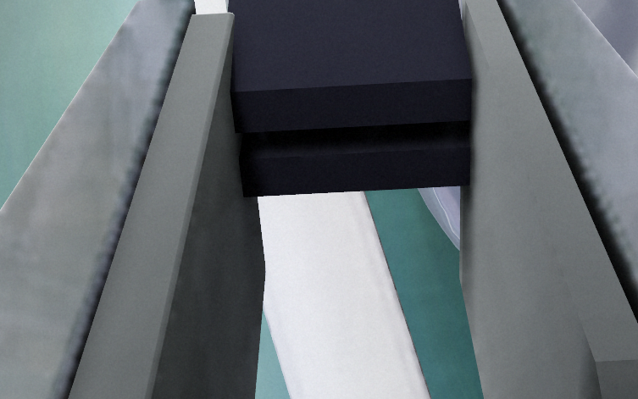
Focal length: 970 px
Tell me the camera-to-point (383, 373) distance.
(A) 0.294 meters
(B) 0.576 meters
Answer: (A)
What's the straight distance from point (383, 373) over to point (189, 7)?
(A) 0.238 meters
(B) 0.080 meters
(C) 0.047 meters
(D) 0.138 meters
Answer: (A)
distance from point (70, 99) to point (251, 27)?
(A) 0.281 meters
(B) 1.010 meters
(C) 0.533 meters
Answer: (A)
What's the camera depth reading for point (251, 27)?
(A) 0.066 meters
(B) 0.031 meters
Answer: (A)
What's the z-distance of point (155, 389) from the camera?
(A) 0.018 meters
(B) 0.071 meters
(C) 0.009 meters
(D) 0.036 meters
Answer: (D)
